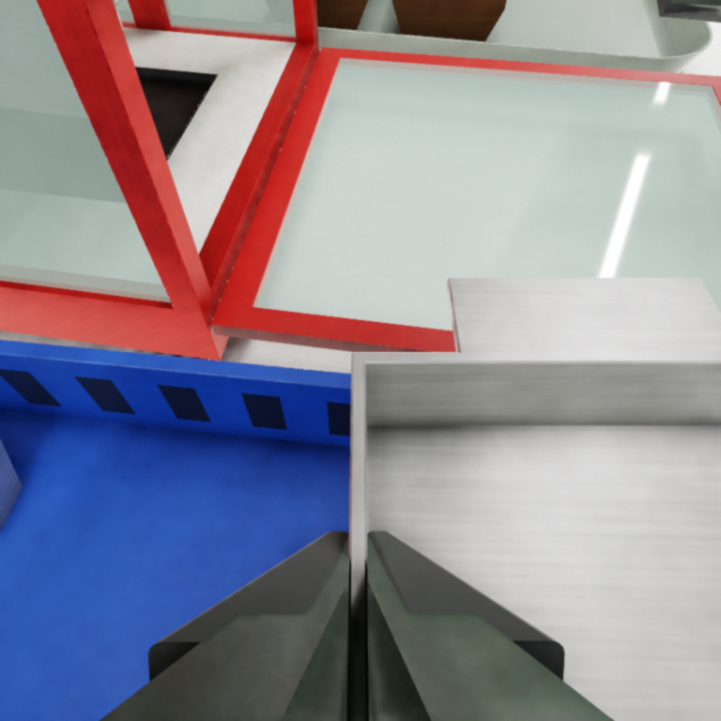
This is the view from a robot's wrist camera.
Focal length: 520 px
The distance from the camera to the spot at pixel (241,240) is 16.2 centimeters.
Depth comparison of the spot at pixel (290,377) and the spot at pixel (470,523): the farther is the spot at pixel (290,377).
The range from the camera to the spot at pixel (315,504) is 13.0 centimeters.
